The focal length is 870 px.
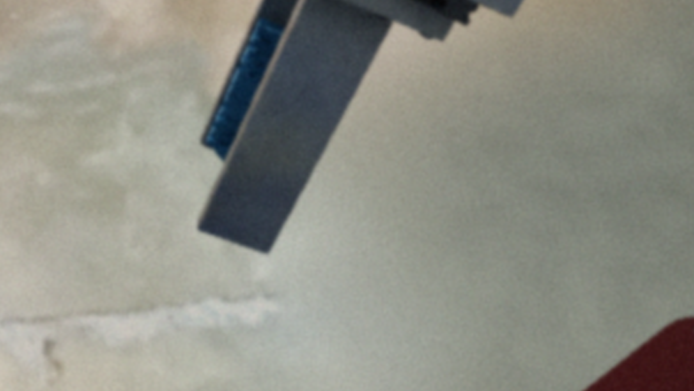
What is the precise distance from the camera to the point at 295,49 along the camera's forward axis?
0.735 feet

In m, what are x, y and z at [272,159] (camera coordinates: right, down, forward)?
(-0.021, -0.010, 0.239)

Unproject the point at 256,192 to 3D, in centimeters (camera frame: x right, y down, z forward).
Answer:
(-2.6, -0.1, 24.4)

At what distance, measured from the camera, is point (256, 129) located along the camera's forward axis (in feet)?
0.768

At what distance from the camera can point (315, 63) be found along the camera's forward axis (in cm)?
22.7

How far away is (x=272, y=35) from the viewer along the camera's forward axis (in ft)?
0.911

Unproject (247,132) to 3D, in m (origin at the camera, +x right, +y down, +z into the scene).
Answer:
(-0.027, -0.017, 0.234)

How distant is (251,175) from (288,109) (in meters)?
0.022

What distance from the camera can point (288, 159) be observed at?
240mm

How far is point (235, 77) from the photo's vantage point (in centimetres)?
28.4

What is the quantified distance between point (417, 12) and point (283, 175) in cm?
6.2

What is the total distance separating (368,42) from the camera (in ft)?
0.740

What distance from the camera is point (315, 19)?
221 mm

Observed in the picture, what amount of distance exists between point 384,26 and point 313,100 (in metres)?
0.026

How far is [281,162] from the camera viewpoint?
0.240m
